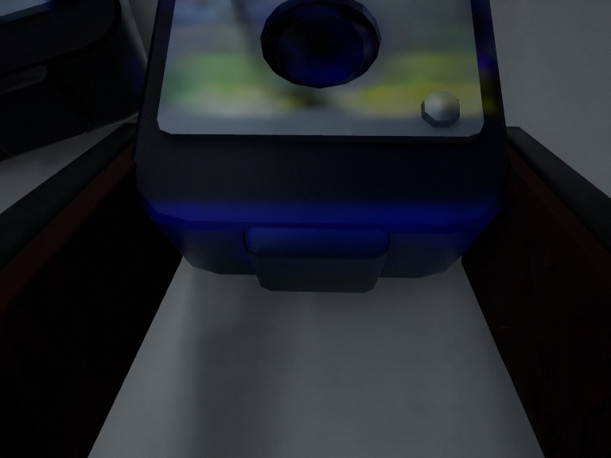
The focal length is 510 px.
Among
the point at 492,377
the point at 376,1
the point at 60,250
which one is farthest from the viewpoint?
the point at 492,377

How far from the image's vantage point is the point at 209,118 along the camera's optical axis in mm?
62

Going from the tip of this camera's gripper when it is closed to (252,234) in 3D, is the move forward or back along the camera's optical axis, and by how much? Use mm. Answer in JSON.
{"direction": "back", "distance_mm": 19}

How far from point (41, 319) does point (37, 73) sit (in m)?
0.061

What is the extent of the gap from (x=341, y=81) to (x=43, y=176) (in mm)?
72

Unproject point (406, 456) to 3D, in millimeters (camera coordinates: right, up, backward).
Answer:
(17, -38, -86)

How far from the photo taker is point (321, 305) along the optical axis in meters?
0.096

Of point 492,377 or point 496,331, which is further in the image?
point 492,377

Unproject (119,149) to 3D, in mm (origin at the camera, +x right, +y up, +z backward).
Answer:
(-23, 10, -65)

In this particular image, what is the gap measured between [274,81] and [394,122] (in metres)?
0.016

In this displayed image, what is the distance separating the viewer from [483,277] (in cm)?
6.9

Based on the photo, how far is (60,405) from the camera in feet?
0.147

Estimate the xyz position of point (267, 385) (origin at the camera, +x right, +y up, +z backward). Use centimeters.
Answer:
(-0.7, -2.8, -9.1)

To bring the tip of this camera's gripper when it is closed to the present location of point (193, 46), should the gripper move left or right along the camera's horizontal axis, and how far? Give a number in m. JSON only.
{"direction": "left", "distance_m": 0.016}

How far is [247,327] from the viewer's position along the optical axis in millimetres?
95

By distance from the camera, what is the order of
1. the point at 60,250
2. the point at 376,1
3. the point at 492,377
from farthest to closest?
1. the point at 492,377
2. the point at 376,1
3. the point at 60,250

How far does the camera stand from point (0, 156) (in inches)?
4.05

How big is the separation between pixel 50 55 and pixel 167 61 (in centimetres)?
3.4

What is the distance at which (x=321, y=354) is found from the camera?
0.303ft

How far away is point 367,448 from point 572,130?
0.251ft

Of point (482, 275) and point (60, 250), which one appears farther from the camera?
point (482, 275)

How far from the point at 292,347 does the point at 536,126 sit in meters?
0.069

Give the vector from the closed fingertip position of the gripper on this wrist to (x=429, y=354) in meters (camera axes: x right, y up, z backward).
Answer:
(0.020, -0.027, -0.014)

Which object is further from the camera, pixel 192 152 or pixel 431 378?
pixel 431 378

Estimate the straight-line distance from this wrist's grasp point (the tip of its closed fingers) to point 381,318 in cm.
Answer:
2.9

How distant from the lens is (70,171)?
58 millimetres

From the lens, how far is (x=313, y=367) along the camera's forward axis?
0.301ft
